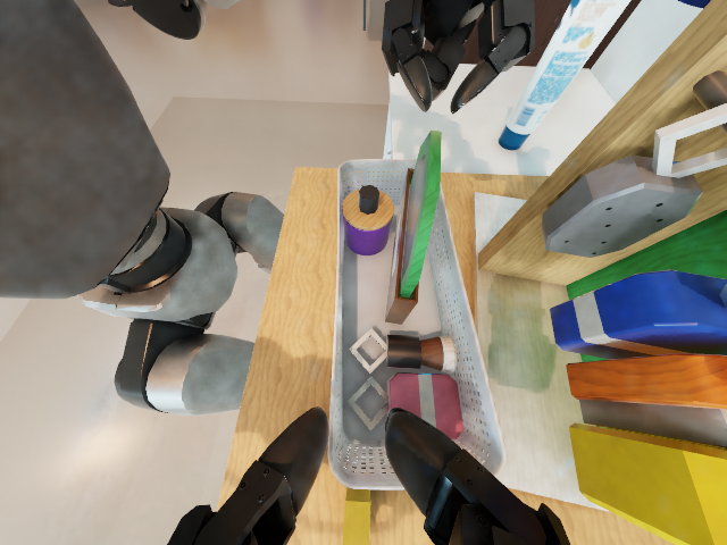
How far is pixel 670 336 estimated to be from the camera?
0.248 feet

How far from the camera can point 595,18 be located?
225 mm

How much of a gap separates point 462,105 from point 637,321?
0.17 m

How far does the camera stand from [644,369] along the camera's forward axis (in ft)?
0.25

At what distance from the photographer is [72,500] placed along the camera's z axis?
2.364 ft

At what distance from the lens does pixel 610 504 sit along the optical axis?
2.88 inches

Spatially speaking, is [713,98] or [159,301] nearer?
[713,98]

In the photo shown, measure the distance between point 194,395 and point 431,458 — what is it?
0.28 metres

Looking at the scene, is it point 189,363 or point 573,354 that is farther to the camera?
point 189,363

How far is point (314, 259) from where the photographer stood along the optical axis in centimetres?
24.3

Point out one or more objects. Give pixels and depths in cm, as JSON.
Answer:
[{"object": "pink block", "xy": [443, 405], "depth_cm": 16.6}, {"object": "grey octagonal block", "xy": [634, 190], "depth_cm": 9.4}, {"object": "mirror", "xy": [431, 187], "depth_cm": 11.9}, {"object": "jar", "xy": [364, 216], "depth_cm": 20.6}, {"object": "dark brown box", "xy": [397, 303], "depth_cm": 16.2}, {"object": "white squeeze tube", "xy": [561, 53], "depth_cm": 24.5}]

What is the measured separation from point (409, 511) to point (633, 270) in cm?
23.8

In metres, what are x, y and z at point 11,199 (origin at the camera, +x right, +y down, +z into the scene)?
(-0.168, -0.035, 0.109)

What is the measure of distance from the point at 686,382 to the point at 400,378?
135 mm

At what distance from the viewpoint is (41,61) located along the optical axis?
11.2cm

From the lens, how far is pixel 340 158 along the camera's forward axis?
144.1cm

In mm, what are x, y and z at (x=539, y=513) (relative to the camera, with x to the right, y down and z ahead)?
(55, 75, 71)

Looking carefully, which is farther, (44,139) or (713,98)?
(44,139)
